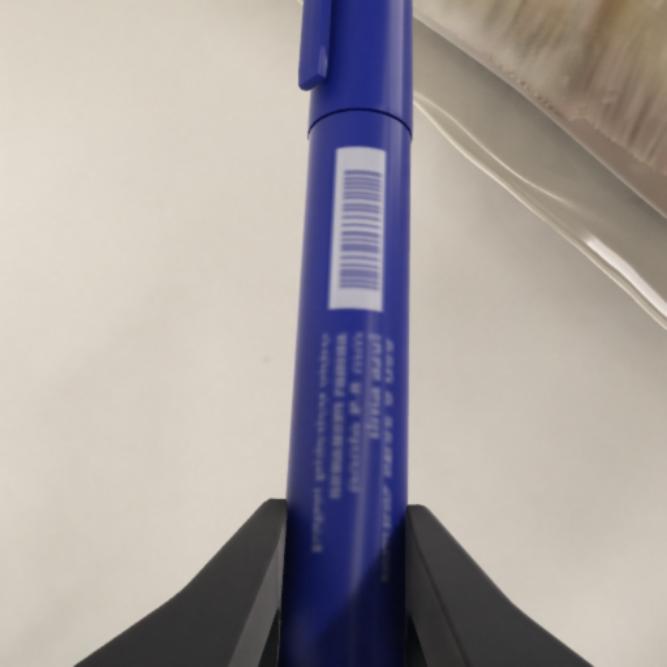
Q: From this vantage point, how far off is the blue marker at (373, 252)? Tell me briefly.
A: Approximately 0.114 m.
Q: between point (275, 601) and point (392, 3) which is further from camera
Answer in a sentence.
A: Point (392, 3) is farther.
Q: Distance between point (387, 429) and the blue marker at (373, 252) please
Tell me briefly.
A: Close to 0.026 m.
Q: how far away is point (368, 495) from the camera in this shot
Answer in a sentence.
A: It's roughly 0.102 m from the lens.
